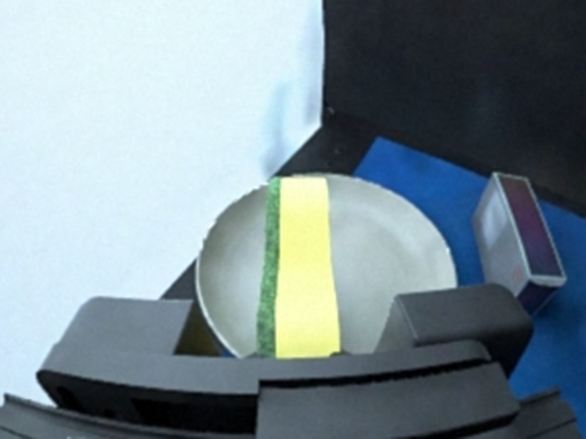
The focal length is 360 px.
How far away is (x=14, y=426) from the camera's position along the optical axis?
0.033m

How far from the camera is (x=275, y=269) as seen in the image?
0.154 meters

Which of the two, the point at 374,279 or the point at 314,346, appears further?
the point at 374,279

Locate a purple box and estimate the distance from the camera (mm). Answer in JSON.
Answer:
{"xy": [523, 243], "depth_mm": 234}

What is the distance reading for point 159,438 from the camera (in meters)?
0.037

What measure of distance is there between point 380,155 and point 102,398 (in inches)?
15.50

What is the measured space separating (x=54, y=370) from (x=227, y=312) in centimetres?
22.6

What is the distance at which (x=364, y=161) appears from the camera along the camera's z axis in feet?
1.280

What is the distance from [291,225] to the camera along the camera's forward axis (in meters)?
0.163

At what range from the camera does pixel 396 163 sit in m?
0.390

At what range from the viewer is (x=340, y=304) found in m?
0.268

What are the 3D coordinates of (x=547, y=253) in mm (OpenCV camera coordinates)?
(194, 30, 227)

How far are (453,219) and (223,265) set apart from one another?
22.4 cm

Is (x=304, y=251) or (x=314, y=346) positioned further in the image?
(x=304, y=251)

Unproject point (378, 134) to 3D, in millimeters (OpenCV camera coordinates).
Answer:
(108, -106, 434)

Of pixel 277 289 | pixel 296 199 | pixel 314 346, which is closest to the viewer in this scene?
pixel 314 346

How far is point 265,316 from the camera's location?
12.8 cm
